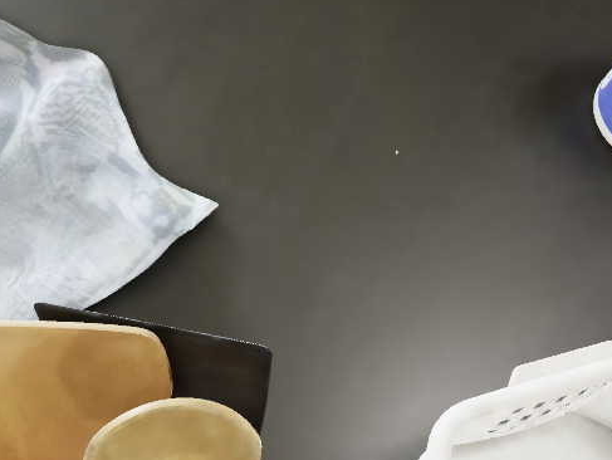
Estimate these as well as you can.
What's the depth to the spot at pixel [47, 10]?

around 61.9 cm

Tell me the distance from the camera to the spot at pixel [219, 98].

around 60.2 cm

Guess how far the spot at pixel [578, 223] is from the lens.

around 59.7 cm

Q: distance between the spot at pixel [415, 234] and the spot at pixel [47, 10]?

around 37.1 cm

Give me the depth of the spot at pixel [431, 126].

around 62.1 cm

How far into the scene is the spot at pixel [122, 63], counting from the camera?

around 60.4 cm

How far away from the viewer does the spot at pixel [415, 234] sit?

around 56.8 cm

